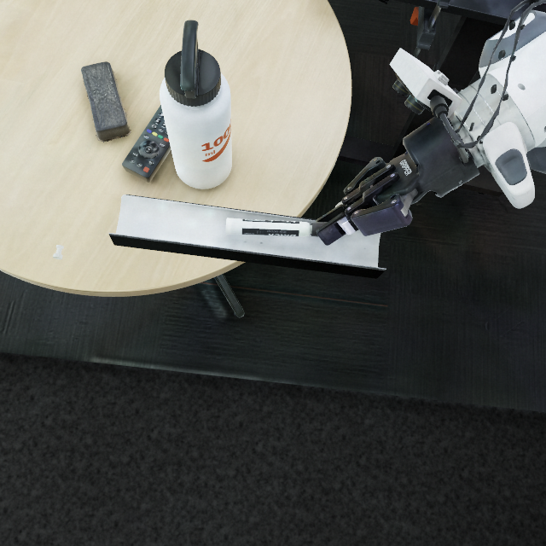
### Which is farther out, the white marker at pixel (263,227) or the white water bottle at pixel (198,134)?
the white water bottle

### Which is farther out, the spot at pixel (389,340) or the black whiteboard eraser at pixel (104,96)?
the spot at pixel (389,340)

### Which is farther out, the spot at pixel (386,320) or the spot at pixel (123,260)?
the spot at pixel (386,320)

